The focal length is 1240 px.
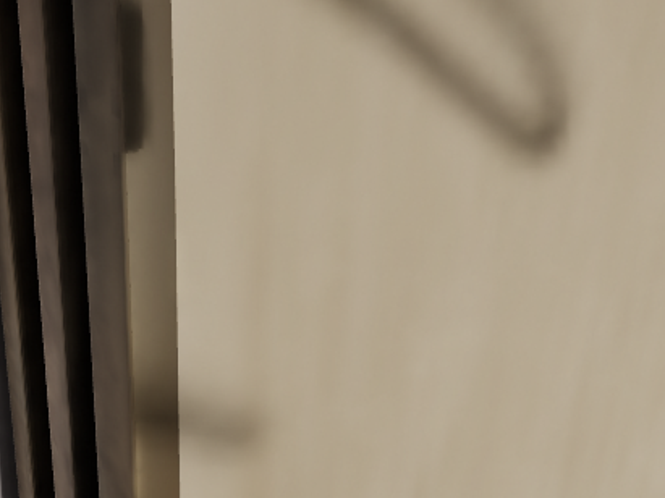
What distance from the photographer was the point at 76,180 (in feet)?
0.639

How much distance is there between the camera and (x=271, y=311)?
0.201 meters

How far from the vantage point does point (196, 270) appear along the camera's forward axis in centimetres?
18.8

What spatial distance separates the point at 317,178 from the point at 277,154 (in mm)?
10

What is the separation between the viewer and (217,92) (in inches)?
6.88

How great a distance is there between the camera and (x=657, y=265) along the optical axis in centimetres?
26.4

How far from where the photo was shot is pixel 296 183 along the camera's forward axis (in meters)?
0.192

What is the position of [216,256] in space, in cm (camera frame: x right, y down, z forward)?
(-1.8, 0.1, 18.9)

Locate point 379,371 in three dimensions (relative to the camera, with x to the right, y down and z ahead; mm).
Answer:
(8, 22, 225)

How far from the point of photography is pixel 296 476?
22.4cm

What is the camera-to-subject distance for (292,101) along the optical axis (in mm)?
184

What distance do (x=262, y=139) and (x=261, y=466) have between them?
0.063 metres

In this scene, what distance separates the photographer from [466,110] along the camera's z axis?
20.9 centimetres

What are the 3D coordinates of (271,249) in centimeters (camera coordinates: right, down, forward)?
(-1.0, 0.0, 19.5)
